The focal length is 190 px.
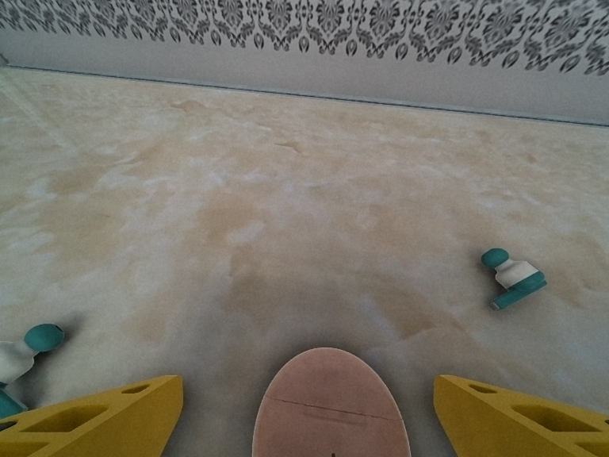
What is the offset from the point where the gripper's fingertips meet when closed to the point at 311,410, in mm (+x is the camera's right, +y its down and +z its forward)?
(1, -1, -10)

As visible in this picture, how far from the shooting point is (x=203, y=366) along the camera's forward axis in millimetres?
86

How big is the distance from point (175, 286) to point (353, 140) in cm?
19.4

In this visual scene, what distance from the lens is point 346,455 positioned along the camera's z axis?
0.183ft

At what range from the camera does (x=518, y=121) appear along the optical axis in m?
0.224

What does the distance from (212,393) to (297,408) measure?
0.138 ft

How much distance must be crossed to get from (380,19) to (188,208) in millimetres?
286

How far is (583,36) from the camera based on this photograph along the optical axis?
0.196 m

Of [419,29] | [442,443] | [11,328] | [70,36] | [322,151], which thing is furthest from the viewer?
[70,36]

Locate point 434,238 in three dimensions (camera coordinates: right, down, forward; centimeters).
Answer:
(8.6, 0.7, 12.7)

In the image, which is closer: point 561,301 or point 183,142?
point 561,301

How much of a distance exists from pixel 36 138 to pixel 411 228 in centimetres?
35.5

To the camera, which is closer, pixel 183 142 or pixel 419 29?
pixel 183 142

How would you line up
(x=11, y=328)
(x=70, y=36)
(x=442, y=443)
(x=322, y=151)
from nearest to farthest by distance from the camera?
(x=442, y=443) → (x=11, y=328) → (x=322, y=151) → (x=70, y=36)

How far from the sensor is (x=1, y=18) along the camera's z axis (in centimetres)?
29.0

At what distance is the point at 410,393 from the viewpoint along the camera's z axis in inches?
3.19

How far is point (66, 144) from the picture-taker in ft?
0.607

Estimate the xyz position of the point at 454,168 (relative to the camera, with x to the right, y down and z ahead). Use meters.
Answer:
(0.134, -0.053, 0.171)

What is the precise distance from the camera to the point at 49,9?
26.8 cm

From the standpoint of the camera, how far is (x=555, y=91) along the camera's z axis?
0.759 ft

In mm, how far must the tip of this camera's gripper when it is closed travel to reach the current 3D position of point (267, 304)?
42

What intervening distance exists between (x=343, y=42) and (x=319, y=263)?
0.914ft

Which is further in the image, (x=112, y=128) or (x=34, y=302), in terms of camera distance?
(x=112, y=128)

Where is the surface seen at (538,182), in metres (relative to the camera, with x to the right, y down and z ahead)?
(0.197, -0.039, 0.162)

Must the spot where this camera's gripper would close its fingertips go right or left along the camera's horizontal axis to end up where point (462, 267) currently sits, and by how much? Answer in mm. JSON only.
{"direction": "right", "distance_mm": 94}

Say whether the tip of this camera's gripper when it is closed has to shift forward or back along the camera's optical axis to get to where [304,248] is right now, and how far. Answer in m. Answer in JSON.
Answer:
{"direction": "forward", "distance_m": 0.050}

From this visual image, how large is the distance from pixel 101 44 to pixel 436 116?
0.491m
